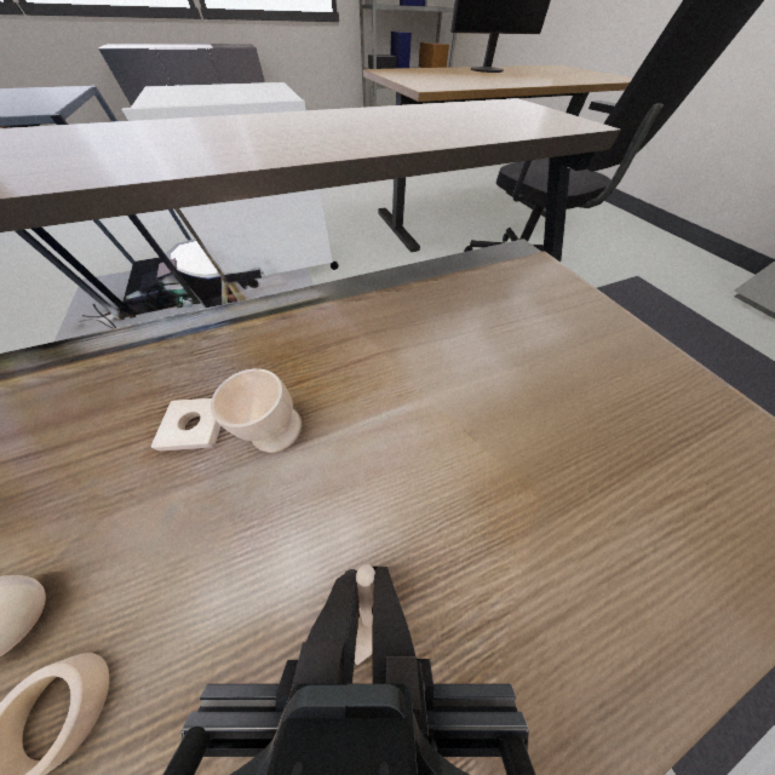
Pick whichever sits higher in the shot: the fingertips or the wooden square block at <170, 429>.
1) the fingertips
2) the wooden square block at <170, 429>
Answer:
2) the wooden square block at <170, 429>
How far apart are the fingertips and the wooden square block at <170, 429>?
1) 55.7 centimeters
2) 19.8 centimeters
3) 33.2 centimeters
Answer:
2) 19.8 centimeters
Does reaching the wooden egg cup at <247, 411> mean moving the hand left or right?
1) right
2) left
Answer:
2) left
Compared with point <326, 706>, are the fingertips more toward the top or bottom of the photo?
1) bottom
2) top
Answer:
2) top
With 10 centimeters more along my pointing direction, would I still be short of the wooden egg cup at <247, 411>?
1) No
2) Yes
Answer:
1) No
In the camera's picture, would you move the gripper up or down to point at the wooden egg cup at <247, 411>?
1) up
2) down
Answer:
1) up
